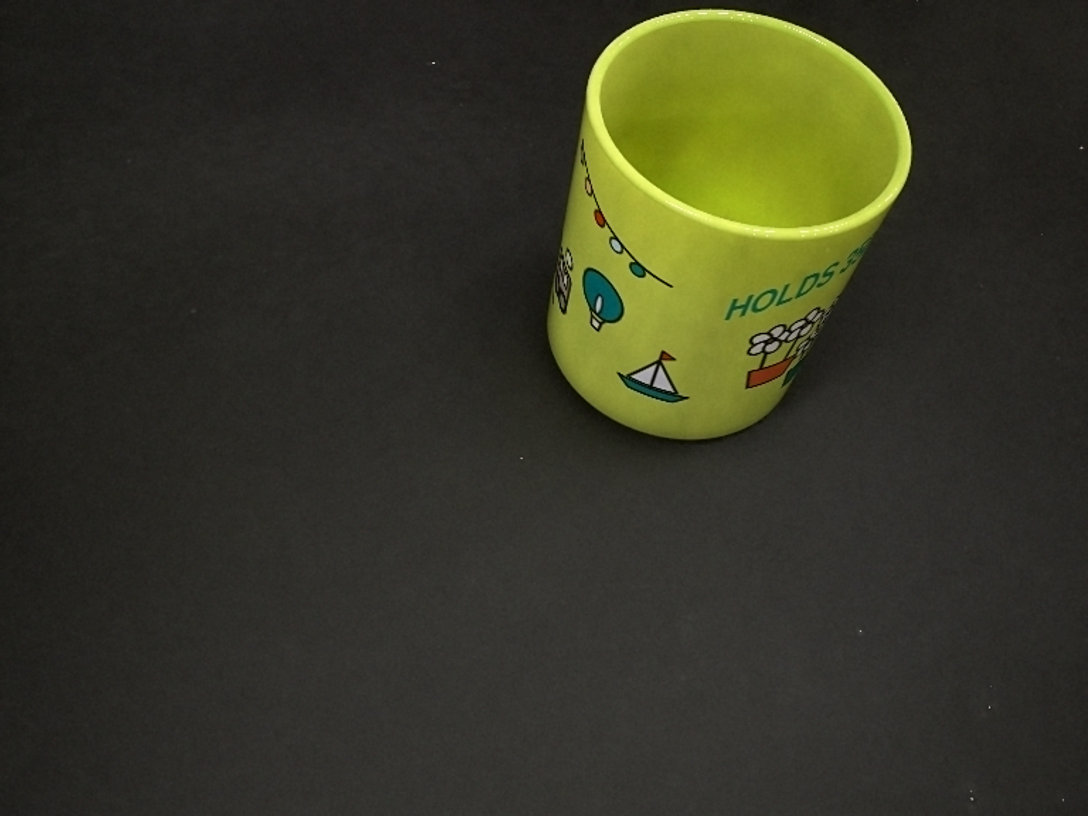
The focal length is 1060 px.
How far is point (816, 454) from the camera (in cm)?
33.3
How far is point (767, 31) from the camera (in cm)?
29.8
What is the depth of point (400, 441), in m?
0.318
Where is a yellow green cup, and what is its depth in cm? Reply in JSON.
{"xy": [738, 237], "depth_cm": 25.1}
